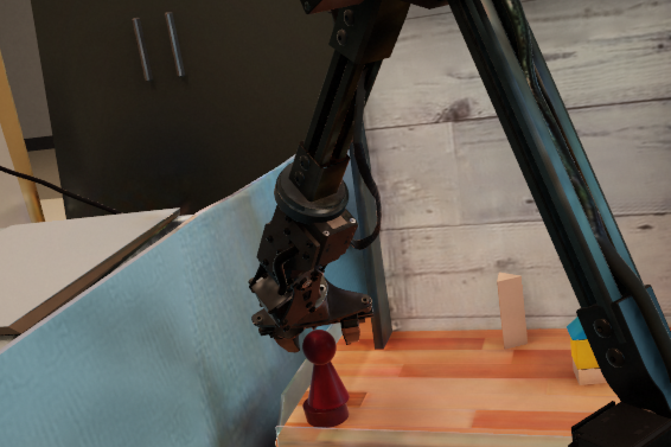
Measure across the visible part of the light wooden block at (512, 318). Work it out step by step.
Real size ≈ 7.6 cm
Endpoints: (508, 274), (516, 346)
Apparent size = √((516 − 508)² + (346 − 274)²) = 72 px
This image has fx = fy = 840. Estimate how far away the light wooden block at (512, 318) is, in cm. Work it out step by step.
Depth = focal length × real size ÷ apparent size = 840 × 7.6 ÷ 72 = 88.7 cm
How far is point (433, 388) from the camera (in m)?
0.80
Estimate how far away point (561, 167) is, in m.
0.36
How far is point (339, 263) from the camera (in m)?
1.17
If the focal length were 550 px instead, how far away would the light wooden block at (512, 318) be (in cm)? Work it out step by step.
Depth = focal length × real size ÷ apparent size = 550 × 7.6 ÷ 72 = 58.1 cm
